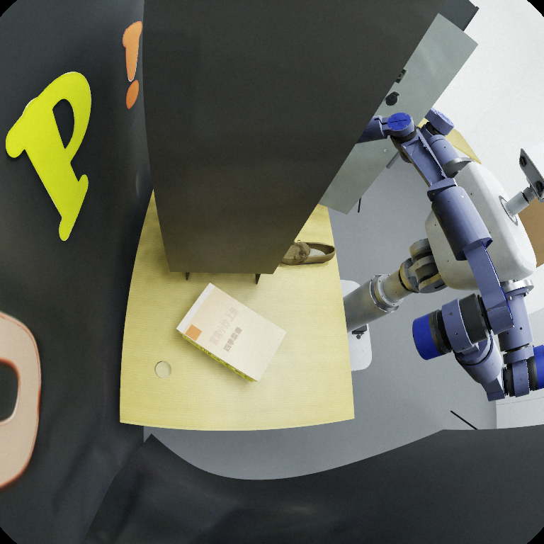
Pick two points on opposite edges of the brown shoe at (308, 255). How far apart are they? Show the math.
True size ≈ 8.4 cm
Edges: (308, 242), (308, 264)
Size in pixels = 264 − 242 = 22 px
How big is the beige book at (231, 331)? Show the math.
True size ≈ 26.7 cm
Edges: (192, 306), (271, 357)
Size in pixels = √((271 − 192)² + (357 − 306)²) = 94 px
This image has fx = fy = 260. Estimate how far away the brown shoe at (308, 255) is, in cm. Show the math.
Depth = focal length × true size ÷ size in pixels = 260 × 8.4 ÷ 22 = 99.3 cm
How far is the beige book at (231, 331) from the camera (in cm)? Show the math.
Depth = focal length × true size ÷ size in pixels = 260 × 26.7 ÷ 94 = 73.9 cm
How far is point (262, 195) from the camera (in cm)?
46.4
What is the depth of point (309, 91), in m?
0.274
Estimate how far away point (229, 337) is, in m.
0.691
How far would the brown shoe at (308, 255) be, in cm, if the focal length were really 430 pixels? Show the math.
Depth = focal length × true size ÷ size in pixels = 430 × 8.4 ÷ 22 = 164.2 cm
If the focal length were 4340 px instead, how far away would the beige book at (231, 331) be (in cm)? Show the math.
Depth = focal length × true size ÷ size in pixels = 4340 × 26.7 ÷ 94 = 1232.7 cm
